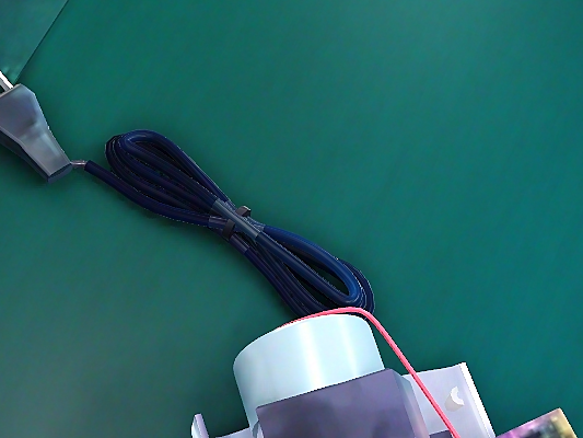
Prompt: From where this photo was taken, how far away is the point at (155, 25)? Tell me briefly.
Response: 670 millimetres from the camera.

Prompt: From where this photo was taken, how far away is the point at (312, 295)? Tell me briefly.
Response: 615 millimetres from the camera.

Prompt: From where this photo was taken, how far away is the point at (473, 54)? Tell me briefly.
Response: 676 millimetres from the camera.

Prompt: From where this photo was taken, how far away is the point at (527, 303)? Tell me briefly.
Response: 620 millimetres from the camera.

Prompt: From where this photo was taken, how far away is the point at (245, 277)? Tell me briefly.
Response: 616 millimetres from the camera.

